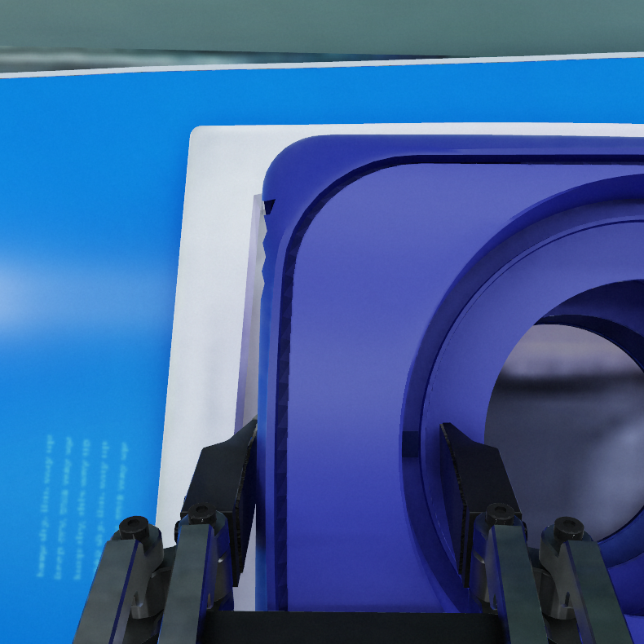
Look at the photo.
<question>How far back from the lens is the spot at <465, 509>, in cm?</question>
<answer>That's 15.9 cm.</answer>
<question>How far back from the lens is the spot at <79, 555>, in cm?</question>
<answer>That's 34.5 cm.</answer>
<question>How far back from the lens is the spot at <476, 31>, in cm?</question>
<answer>That's 39.1 cm.</answer>
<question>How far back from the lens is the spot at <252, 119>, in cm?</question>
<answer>That's 36.4 cm.</answer>
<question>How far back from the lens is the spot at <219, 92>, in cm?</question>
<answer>That's 36.6 cm.</answer>
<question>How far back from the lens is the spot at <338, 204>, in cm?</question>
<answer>That's 18.2 cm.</answer>
